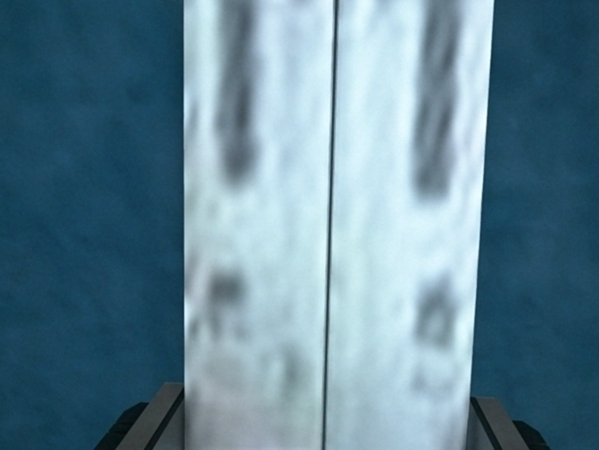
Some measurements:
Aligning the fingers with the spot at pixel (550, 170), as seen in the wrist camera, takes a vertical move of 6 centimetres up.
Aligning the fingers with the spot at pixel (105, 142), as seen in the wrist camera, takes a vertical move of 7 centimetres up.
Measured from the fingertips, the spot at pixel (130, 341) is 10 centimetres away.
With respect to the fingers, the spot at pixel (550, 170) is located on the right.
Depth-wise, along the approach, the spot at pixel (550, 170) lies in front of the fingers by 7 centimetres.
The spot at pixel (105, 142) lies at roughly 21 centimetres from the camera.
